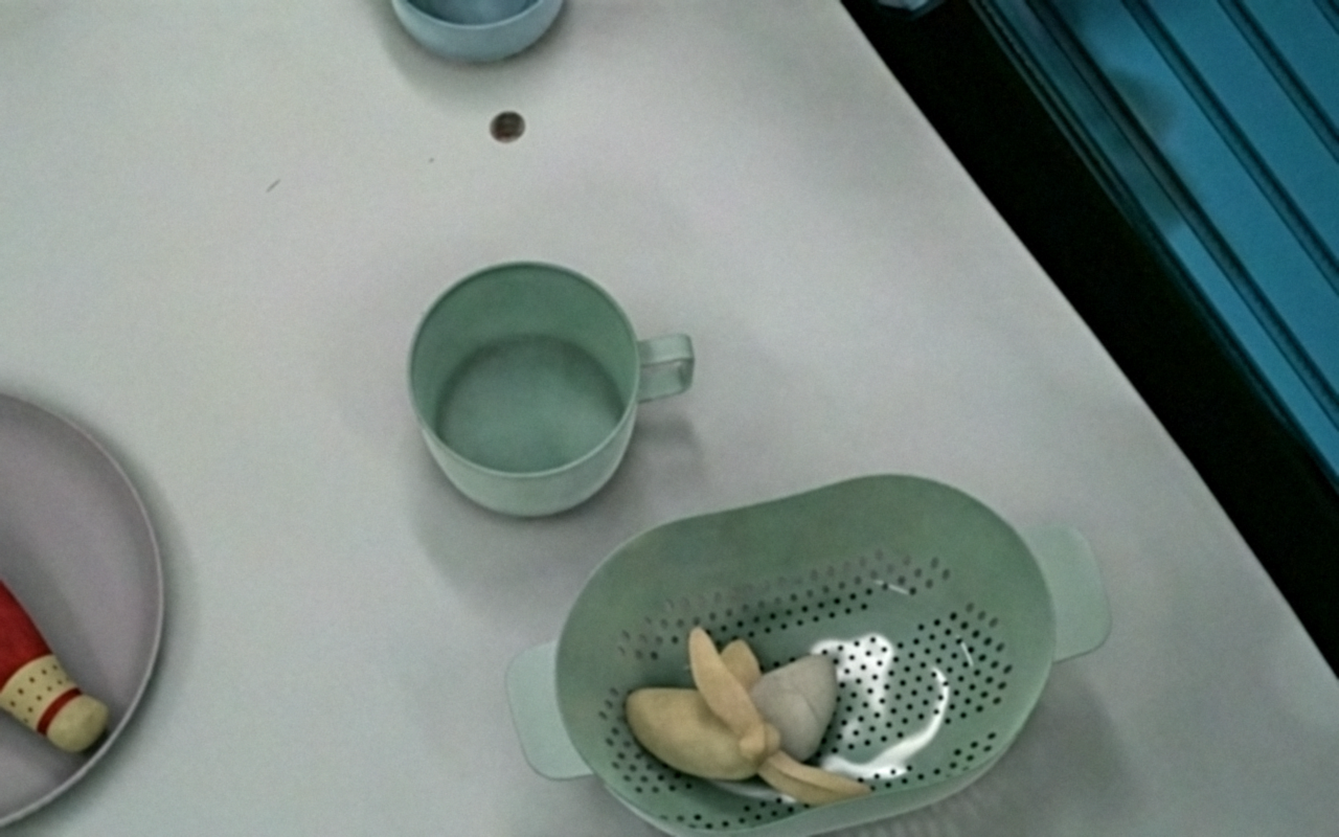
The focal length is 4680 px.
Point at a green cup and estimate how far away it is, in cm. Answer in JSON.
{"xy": [548, 400], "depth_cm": 256.8}
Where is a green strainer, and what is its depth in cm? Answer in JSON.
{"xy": [565, 733], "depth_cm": 239.5}
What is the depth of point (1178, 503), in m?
2.544
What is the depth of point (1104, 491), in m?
2.547
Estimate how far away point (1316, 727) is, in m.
2.496
